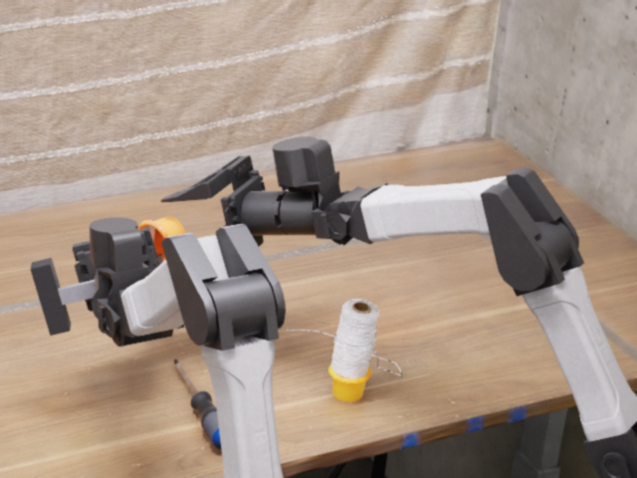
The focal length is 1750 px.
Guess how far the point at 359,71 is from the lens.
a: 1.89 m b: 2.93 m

b: 2.93 m

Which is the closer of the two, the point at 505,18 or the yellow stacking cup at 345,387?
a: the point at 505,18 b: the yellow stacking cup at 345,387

b: the yellow stacking cup at 345,387

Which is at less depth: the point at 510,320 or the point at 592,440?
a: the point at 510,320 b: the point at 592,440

b: the point at 592,440

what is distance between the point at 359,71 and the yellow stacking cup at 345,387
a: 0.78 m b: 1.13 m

a: 0.78 m

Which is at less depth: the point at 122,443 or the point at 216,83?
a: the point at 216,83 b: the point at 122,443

b: the point at 122,443

